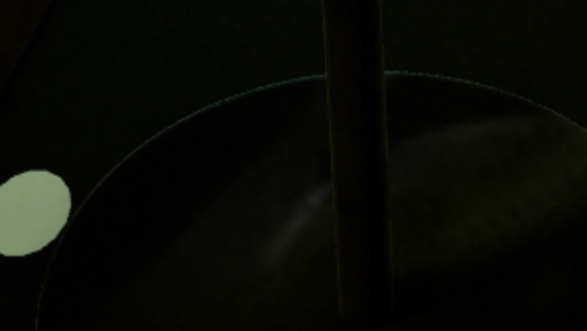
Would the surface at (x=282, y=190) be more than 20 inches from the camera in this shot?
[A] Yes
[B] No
[A] Yes
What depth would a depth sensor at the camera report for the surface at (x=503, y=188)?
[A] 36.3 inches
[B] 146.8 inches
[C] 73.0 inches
[A] 36.3 inches
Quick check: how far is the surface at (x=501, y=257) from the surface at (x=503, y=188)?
0.6 inches
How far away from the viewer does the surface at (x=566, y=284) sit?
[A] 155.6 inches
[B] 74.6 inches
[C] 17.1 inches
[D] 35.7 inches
[D] 35.7 inches
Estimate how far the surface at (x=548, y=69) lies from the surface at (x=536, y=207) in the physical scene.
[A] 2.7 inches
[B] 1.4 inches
[A] 2.7 inches
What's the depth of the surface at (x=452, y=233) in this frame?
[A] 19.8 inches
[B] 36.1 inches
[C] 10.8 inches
[B] 36.1 inches
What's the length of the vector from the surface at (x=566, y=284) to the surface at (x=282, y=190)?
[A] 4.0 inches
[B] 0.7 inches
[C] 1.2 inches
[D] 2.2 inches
[D] 2.2 inches
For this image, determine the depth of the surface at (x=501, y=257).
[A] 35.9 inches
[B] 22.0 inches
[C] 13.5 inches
[A] 35.9 inches
